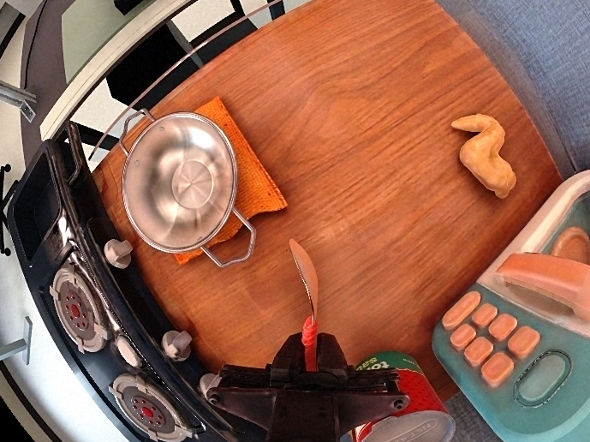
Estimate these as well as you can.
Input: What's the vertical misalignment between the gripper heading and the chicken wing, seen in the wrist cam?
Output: up 11.6 cm
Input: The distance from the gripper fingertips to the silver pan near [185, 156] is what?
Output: 17.1 cm
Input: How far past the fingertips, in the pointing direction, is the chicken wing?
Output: 0.7 cm
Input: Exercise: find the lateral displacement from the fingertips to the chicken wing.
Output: right 14.3 cm
